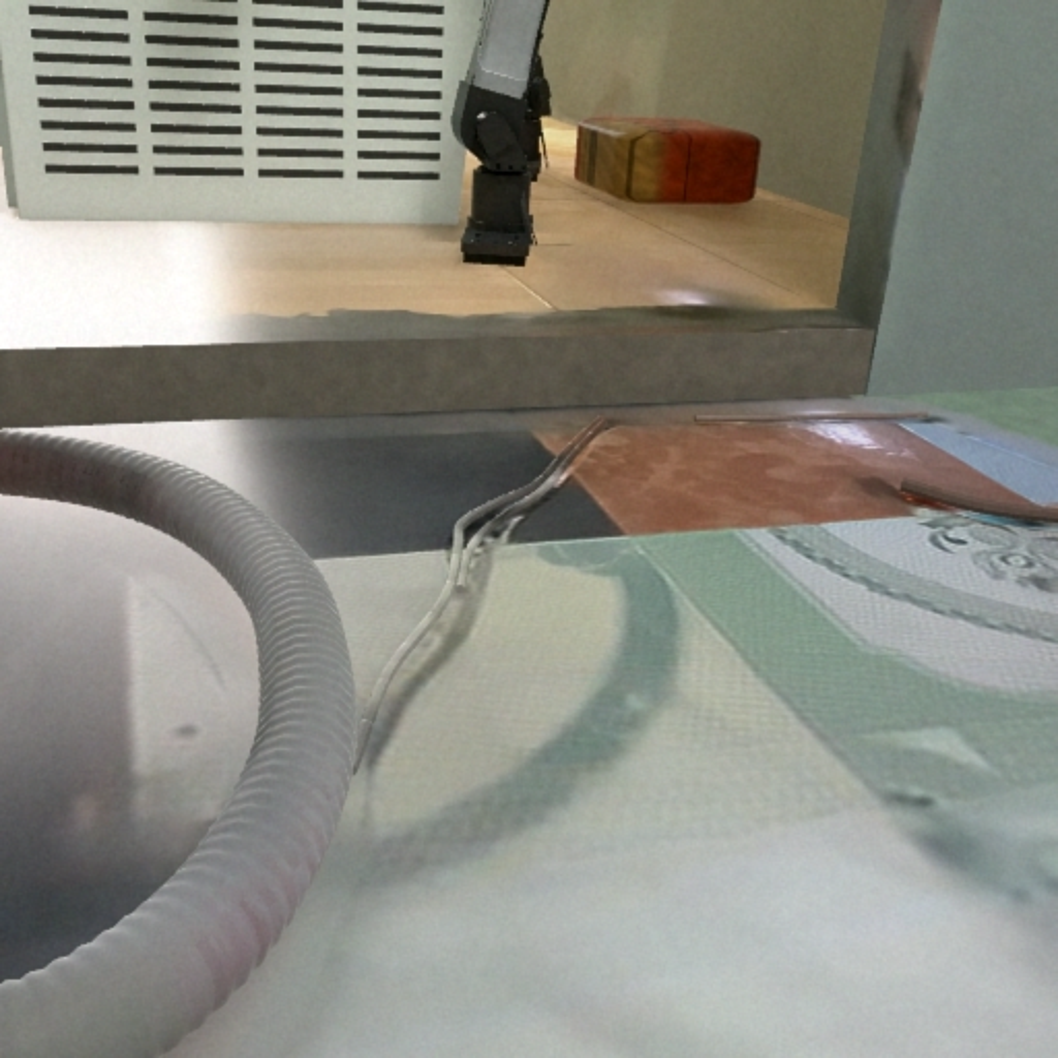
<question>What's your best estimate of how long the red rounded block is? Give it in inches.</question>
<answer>10.4 inches</answer>
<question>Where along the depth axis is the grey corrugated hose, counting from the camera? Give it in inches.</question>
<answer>13.7 inches</answer>
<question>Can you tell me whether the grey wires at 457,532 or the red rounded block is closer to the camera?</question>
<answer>The grey wires</answer>
